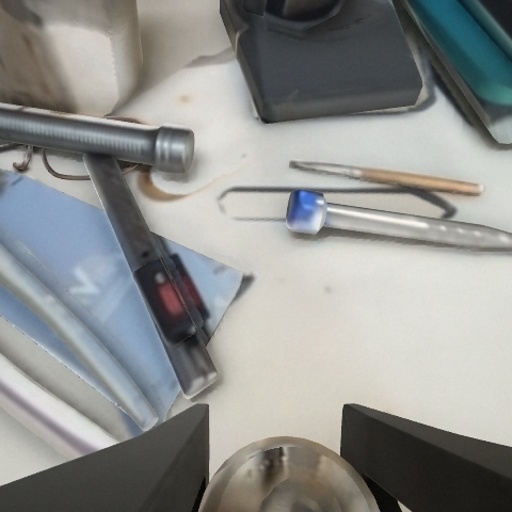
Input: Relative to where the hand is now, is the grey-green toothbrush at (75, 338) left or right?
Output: left
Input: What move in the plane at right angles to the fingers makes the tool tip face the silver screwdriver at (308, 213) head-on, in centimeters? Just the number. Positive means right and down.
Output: [+2.3, -3.2]
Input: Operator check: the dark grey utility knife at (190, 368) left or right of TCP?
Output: left
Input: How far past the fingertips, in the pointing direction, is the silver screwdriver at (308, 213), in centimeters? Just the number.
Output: 10.2
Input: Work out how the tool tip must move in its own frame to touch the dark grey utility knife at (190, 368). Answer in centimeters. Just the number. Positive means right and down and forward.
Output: [-2.2, +1.4, +6.2]
